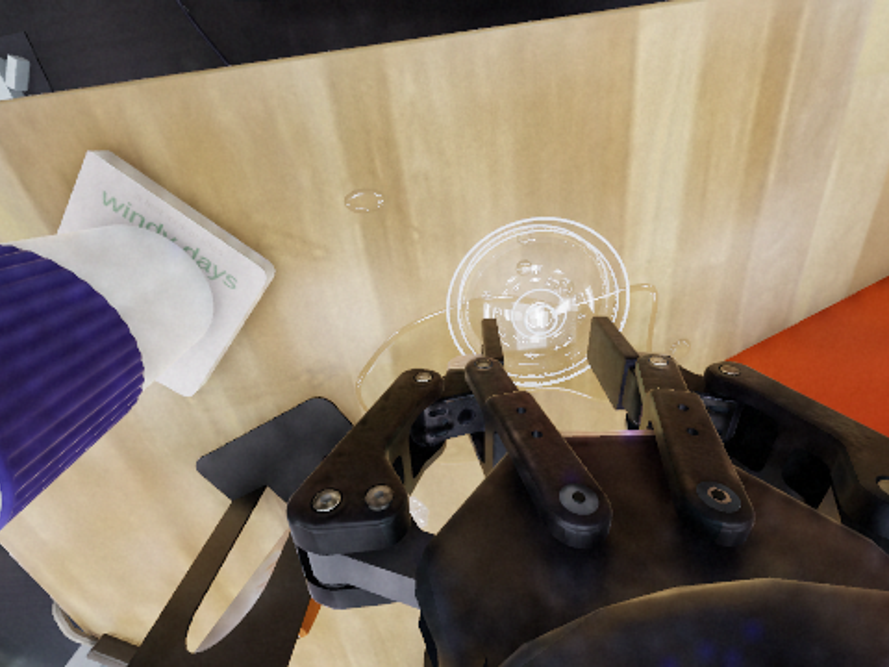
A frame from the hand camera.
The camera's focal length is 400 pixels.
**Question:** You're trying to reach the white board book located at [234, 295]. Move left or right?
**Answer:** Left.

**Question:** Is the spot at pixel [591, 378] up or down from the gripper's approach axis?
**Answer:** Down.

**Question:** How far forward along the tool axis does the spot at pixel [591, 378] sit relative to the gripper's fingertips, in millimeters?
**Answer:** About 52 millimeters.

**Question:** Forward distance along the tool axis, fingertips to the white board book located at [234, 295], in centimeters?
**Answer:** About 4.1 centimeters.

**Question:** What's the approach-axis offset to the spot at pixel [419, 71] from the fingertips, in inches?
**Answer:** About 2.1 inches.

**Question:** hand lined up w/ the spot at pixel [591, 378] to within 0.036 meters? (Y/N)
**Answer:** N.

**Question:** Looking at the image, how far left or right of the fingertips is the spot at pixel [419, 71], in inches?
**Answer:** 2.1 inches left.

